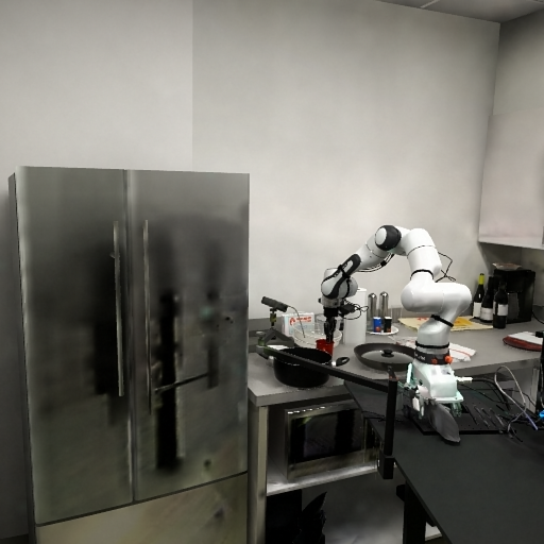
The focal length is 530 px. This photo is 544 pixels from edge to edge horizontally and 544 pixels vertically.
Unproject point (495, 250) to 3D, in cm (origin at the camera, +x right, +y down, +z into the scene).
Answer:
(146.0, -14.2, 344.1)

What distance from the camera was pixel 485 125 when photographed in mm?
3255

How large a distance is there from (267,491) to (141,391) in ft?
2.356

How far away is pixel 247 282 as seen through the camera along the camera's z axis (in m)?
1.964

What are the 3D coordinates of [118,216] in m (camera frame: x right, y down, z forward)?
(-0.496, -0.180, 1.701)

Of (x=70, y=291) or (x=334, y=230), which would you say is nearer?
(x=70, y=291)

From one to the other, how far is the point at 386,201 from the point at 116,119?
1.553 metres

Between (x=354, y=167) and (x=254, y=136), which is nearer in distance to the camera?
(x=254, y=136)

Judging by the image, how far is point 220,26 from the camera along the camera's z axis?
2578 millimetres

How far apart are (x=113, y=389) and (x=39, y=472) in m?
0.340

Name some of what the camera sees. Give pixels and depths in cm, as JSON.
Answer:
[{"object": "wine bottle", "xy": [477, 302], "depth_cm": 333.4}]

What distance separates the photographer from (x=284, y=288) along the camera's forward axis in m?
2.924

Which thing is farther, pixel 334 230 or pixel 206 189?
pixel 334 230

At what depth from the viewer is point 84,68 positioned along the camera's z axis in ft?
7.831

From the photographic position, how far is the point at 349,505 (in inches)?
108.45

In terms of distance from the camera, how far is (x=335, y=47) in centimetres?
281.4

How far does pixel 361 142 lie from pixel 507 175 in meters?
0.931

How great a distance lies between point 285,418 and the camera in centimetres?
216.2
